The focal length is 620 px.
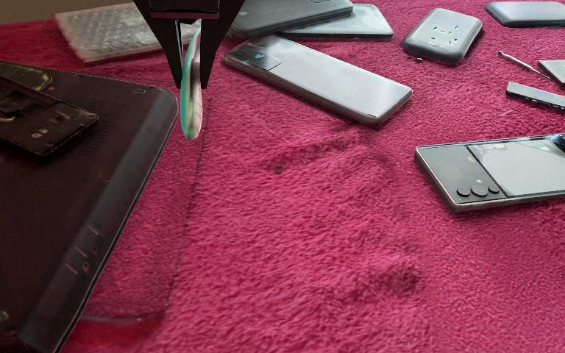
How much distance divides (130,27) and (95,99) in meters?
0.16

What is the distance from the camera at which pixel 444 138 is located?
51.1 cm

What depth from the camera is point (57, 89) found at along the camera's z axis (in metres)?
0.46

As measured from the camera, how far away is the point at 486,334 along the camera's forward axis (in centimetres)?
35.4

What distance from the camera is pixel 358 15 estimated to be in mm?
673

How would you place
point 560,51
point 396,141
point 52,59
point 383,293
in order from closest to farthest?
point 383,293, point 396,141, point 52,59, point 560,51

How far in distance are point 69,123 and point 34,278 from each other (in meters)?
0.13

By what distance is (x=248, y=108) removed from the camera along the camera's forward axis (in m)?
0.52

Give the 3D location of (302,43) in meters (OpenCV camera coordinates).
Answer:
(0.021, -0.136, 0.626)

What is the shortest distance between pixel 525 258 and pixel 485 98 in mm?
211

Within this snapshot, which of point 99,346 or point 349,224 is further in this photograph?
point 349,224

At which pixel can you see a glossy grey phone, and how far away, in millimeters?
(314,75), 557 millimeters

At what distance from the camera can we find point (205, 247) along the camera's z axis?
1.275 ft

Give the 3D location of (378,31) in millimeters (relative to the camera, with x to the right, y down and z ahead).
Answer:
(100, -151, 645)

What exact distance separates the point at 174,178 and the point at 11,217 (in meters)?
0.12

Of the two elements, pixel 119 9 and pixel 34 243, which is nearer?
pixel 34 243

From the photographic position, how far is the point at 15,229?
1.141 feet

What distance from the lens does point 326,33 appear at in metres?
0.63
